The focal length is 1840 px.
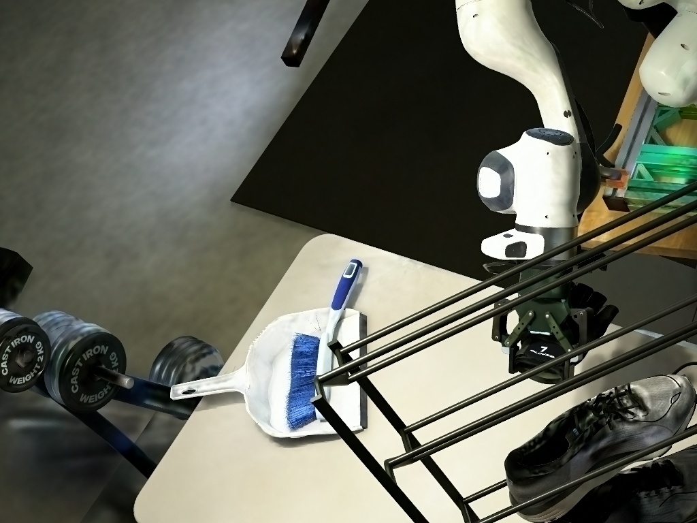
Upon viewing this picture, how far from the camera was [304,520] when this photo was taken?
9.614 feet

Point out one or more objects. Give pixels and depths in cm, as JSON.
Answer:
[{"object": "black rack", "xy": [414, 445], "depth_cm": 242.1}]

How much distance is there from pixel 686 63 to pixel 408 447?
0.80 meters

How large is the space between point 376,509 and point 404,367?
0.848ft

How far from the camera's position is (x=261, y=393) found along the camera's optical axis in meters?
3.09

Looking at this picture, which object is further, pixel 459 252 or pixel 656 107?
pixel 459 252

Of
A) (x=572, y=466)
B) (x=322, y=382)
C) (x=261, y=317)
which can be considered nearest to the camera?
(x=322, y=382)

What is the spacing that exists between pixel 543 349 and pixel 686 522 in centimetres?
33.0

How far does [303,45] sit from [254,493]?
74.1 centimetres

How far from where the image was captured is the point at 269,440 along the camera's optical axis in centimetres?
305.2

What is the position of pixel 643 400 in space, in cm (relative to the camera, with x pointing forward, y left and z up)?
(243.0, -39.0, -18.4)

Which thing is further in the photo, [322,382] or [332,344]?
[332,344]

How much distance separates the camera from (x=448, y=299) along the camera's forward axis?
7.278 ft

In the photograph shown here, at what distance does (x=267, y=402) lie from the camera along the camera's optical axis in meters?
3.09

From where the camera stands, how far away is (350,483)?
9.631 feet

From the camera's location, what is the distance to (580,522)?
263.3cm

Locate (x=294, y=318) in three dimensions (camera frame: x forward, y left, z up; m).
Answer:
(3.126, 0.092, -0.097)

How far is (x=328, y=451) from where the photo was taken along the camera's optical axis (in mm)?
2989
